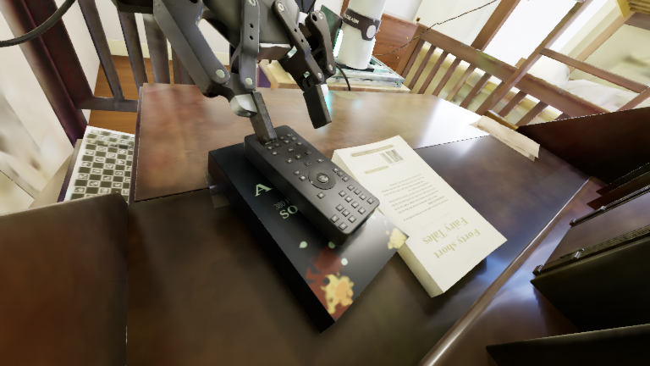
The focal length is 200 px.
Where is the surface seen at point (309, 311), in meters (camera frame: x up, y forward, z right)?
(-0.098, 0.155, -0.012)

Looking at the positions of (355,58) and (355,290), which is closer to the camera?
(355,290)

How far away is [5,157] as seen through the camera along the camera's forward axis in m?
0.639

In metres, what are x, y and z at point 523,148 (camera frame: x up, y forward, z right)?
(0.095, 0.559, 0.549)

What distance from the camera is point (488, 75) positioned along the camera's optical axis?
110.4cm

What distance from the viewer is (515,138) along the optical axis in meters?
0.586

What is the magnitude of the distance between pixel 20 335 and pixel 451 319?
26.1 centimetres

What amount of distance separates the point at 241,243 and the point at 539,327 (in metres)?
0.303

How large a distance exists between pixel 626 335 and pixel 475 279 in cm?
12.0

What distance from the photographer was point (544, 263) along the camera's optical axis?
26.7cm

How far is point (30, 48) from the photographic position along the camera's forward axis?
454 millimetres

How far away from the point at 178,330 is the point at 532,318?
320 mm

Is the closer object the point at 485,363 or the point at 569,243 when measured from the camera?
the point at 485,363

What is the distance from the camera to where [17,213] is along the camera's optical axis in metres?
0.075

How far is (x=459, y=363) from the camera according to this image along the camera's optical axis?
16.1cm

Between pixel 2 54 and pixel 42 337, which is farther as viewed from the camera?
pixel 2 54

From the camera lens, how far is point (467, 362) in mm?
163
